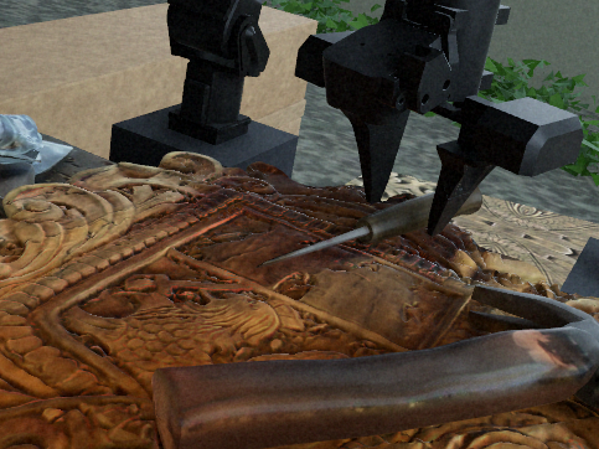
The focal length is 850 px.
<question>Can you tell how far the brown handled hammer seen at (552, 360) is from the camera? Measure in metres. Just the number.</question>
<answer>0.403</answer>
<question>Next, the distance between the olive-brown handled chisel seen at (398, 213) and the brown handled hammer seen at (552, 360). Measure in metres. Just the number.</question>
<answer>0.173</answer>
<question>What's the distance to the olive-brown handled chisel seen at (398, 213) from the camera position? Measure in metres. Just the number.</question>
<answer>0.551</answer>
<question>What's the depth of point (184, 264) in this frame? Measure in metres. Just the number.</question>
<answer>0.481</answer>
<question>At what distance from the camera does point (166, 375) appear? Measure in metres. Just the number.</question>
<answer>0.332</answer>
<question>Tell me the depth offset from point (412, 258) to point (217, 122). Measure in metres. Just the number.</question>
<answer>0.319</answer>
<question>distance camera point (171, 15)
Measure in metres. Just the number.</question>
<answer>0.810</answer>
